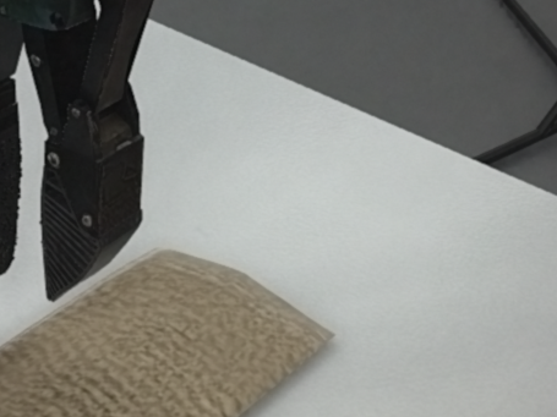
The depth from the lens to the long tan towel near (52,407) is 573mm.
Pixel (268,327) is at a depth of 638mm.
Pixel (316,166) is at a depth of 768mm.
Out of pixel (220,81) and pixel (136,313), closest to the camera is pixel (136,313).
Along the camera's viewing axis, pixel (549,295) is 696mm out.
